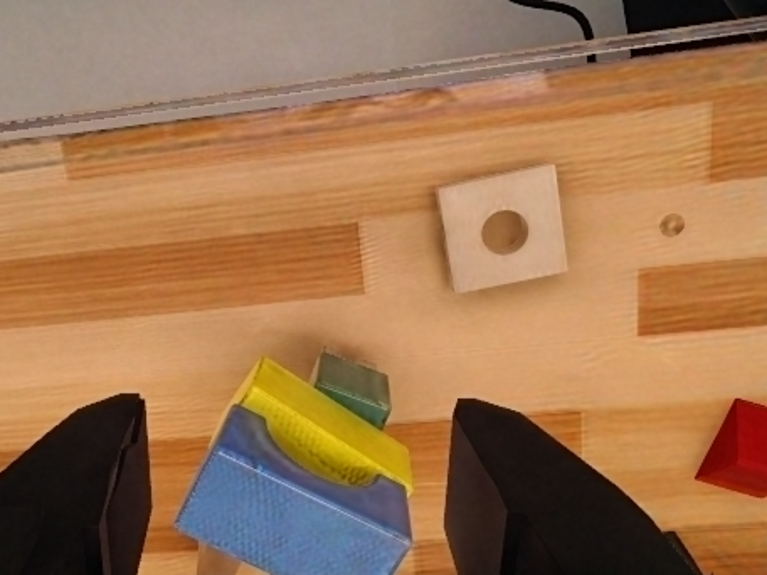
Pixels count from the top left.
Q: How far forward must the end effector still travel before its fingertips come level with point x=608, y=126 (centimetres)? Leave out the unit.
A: 15.9
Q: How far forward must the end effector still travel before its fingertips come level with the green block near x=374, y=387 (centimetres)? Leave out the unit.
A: 12.0
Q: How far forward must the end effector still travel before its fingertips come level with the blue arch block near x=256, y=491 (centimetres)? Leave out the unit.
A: 5.4
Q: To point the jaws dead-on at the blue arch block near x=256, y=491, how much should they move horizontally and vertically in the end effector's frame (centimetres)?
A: 1.0 to the left / 4.4 down
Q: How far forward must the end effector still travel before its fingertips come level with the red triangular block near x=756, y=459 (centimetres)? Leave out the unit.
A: 13.1
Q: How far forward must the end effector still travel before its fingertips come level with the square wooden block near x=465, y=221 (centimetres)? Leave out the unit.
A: 15.2
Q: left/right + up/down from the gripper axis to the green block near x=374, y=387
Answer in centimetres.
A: 3.1 to the right / 4.4 down
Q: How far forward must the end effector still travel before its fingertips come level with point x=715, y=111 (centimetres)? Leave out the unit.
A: 15.6
